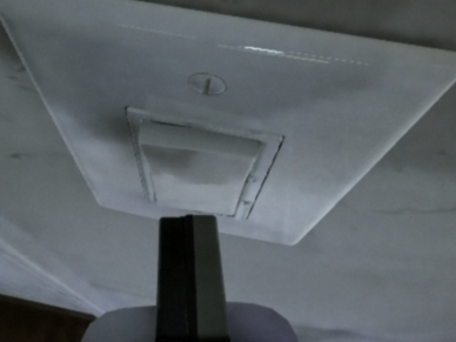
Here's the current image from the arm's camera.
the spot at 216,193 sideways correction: 9 mm right.
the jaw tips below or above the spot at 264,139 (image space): Below.
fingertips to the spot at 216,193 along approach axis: 27 mm.
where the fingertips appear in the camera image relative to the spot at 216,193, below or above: Below.
